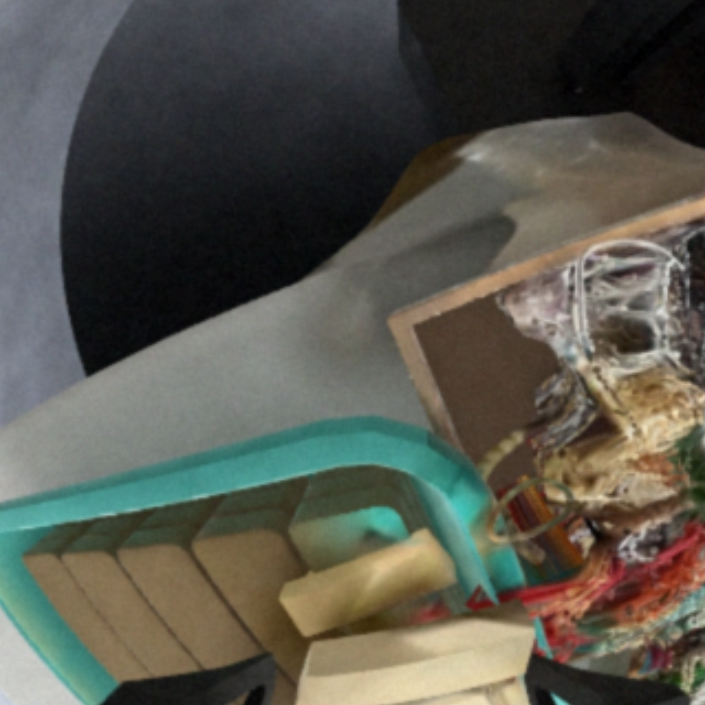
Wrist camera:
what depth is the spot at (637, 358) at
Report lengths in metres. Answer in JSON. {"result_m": 0.134}
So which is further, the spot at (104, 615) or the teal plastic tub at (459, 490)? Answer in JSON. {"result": "spot at (104, 615)"}
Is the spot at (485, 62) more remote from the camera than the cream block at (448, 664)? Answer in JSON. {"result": true}
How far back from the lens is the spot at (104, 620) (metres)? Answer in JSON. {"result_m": 0.199}
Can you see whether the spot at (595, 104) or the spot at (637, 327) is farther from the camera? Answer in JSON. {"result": "spot at (595, 104)"}
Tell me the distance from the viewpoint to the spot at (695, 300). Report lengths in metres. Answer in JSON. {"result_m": 0.140}
